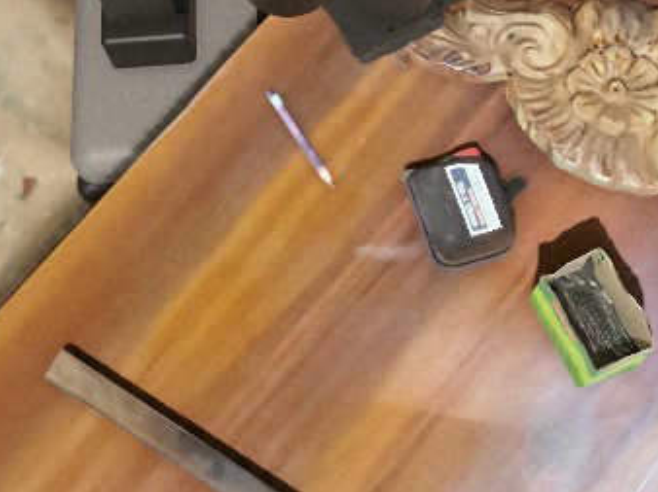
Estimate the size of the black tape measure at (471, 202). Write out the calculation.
Physical size ~ 8.9 cm
Edges: (455, 153), (492, 262)
Size in the image = sqrt((492 - 455)**2 + (262 - 153)**2) = 115 px
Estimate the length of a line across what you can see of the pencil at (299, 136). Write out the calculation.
Physical size ~ 9.9 cm
Edges: (268, 90), (334, 188)
Size in the image = sqrt((334 - 268)**2 + (188 - 90)**2) = 118 px
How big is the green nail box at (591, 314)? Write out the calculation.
Physical size ~ 9.2 cm
Edges: (564, 265), (623, 373)
Size in the image = sqrt((623 - 564)**2 + (373 - 265)**2) = 123 px
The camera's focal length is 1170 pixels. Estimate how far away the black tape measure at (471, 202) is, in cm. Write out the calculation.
Depth = focal length * physical size / size in the image = 1170 * 8.9 / 115 = 90.5 cm
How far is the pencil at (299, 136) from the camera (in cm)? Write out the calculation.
Depth = focal length * physical size / size in the image = 1170 * 9.9 / 118 = 98.2 cm
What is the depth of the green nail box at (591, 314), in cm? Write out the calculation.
Depth = focal length * physical size / size in the image = 1170 * 9.2 / 123 = 87.5 cm
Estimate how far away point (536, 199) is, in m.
0.920
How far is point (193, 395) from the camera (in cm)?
89.2
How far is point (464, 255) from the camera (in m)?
0.880
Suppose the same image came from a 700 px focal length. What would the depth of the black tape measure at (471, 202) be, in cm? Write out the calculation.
Depth = focal length * physical size / size in the image = 700 * 8.9 / 115 = 54.2 cm
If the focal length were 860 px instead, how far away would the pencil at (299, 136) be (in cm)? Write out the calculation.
Depth = focal length * physical size / size in the image = 860 * 9.9 / 118 = 72.2 cm
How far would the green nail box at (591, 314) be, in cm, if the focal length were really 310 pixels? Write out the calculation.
Depth = focal length * physical size / size in the image = 310 * 9.2 / 123 = 23.2 cm
